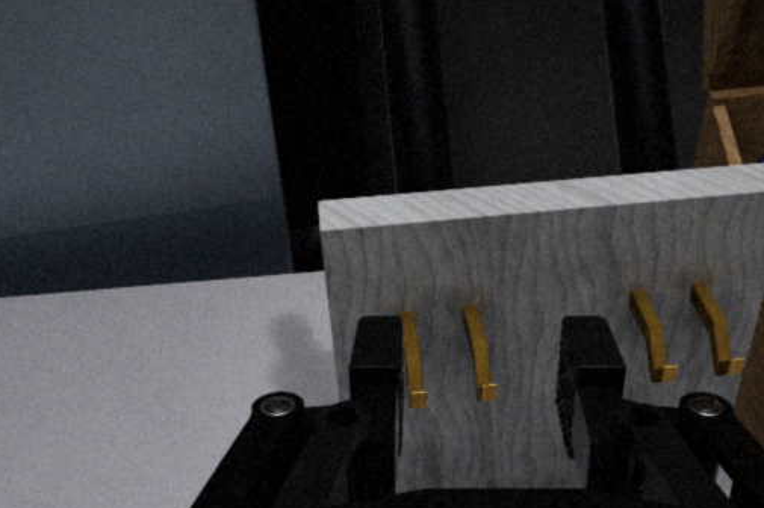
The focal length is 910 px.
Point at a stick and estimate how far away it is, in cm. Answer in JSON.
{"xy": [642, 88], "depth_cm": 25.9}
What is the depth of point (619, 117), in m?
0.263
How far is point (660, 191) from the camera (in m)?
0.243
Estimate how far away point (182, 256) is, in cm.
59.8
